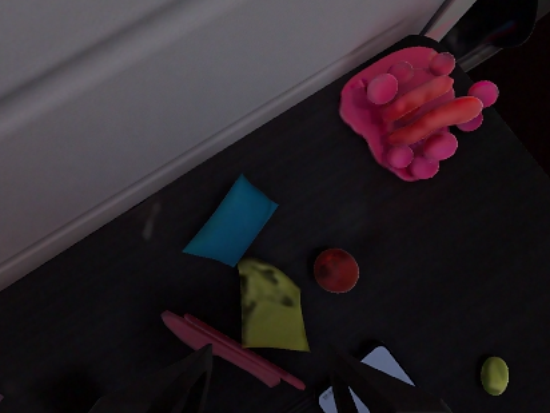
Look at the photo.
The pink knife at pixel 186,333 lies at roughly 20 centimeters from the camera.
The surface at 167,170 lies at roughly 19 centimeters from the camera.
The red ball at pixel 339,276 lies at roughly 18 centimeters from the camera.
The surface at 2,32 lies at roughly 6 centimeters from the camera.
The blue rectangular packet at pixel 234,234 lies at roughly 18 centimeters from the camera.
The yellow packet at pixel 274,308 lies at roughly 19 centimeters from the camera.
